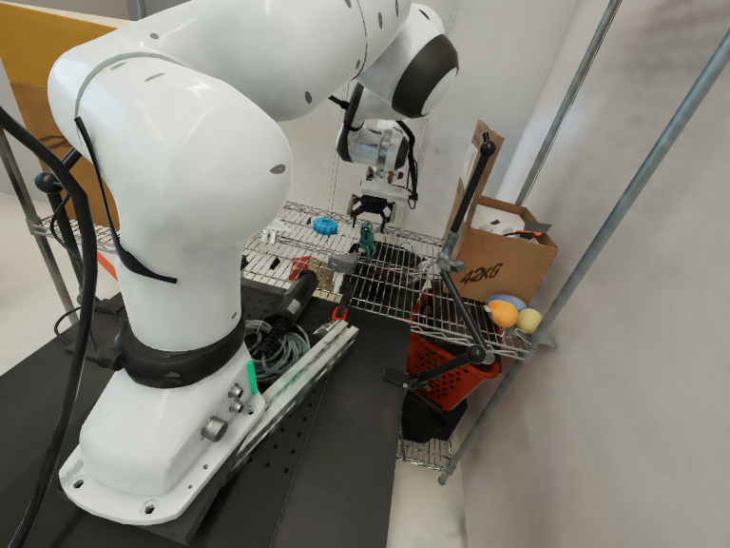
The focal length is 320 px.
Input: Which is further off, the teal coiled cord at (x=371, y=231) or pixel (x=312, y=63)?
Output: teal coiled cord at (x=371, y=231)
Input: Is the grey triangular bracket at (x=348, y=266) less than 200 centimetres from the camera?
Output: Yes
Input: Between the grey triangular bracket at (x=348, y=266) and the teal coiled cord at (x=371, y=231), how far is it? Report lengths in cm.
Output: 21.1
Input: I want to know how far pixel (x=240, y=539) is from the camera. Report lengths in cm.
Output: 36.6
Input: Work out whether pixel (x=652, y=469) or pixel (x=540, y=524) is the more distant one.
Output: pixel (x=540, y=524)
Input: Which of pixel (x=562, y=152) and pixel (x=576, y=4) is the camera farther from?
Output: pixel (x=576, y=4)
